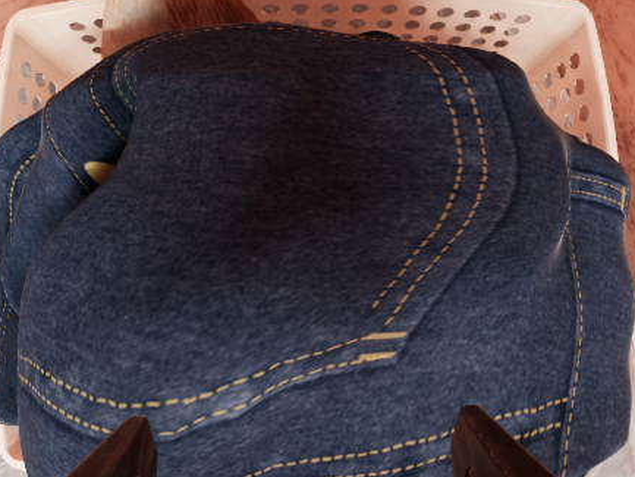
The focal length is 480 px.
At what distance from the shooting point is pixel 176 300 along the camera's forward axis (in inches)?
5.40

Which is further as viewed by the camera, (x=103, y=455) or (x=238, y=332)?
(x=238, y=332)

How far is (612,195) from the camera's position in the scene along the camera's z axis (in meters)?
0.170

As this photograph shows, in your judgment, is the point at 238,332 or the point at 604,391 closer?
the point at 238,332

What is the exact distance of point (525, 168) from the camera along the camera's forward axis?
0.458ft

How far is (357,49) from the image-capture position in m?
0.144

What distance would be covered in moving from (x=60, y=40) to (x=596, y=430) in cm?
34.4

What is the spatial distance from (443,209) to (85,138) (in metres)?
0.117

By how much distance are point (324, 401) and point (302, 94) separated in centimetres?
9.2

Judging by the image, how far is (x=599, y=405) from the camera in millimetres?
161

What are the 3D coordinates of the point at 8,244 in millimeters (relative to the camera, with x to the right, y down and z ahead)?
(-115, 4, 153)

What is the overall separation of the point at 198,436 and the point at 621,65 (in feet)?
1.155

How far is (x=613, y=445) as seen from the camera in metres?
0.165

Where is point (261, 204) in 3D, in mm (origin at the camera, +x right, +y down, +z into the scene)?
(-16, -10, 138)

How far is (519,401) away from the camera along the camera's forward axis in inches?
5.55

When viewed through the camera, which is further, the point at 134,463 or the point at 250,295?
the point at 250,295

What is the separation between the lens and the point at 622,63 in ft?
0.929

